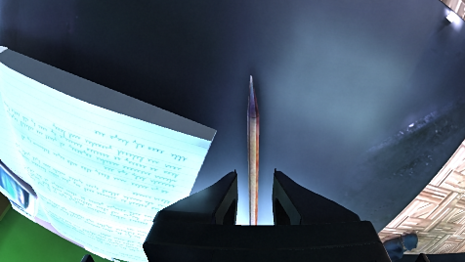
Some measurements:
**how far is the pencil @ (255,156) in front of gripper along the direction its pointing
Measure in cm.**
Something like 3.6 cm.

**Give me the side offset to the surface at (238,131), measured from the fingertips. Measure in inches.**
Something like 0.4 in left.

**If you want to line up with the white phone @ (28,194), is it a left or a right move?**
Left, as far as I can tell.

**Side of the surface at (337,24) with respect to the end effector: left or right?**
The surface at (337,24)? right.

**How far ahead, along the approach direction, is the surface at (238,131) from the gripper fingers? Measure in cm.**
Around 4.0 cm to go.

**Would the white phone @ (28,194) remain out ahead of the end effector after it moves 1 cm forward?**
yes

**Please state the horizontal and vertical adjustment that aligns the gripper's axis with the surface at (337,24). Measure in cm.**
It's 4.9 cm right and 9.2 cm up.

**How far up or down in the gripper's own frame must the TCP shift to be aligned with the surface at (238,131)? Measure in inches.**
Move 0.6 in up.

